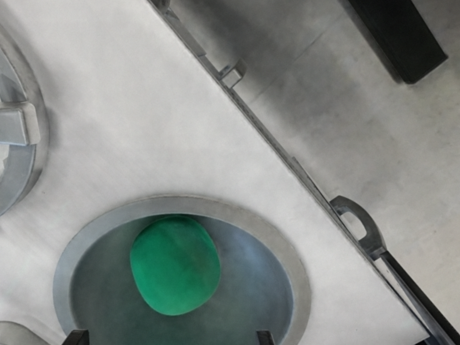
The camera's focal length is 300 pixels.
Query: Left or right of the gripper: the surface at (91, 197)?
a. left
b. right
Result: a
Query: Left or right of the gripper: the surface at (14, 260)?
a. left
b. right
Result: a
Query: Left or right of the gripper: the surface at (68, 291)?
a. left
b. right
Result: a
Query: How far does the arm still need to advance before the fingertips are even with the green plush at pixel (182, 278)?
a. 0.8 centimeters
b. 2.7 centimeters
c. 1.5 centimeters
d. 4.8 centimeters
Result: d
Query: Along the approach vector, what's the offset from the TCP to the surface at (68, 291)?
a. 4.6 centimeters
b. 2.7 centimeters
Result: a
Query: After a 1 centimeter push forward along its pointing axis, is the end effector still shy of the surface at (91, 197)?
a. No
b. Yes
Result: b
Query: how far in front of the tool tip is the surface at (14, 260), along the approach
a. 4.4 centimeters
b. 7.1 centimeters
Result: a
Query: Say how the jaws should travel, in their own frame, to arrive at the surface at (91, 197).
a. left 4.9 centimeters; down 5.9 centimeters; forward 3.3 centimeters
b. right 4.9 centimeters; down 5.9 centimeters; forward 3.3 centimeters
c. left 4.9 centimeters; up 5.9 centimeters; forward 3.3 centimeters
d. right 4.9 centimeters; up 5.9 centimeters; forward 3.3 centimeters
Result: c
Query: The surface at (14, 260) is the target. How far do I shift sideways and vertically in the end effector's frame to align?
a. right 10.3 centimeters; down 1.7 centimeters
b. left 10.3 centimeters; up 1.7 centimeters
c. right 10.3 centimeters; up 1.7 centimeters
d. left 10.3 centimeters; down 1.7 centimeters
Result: b
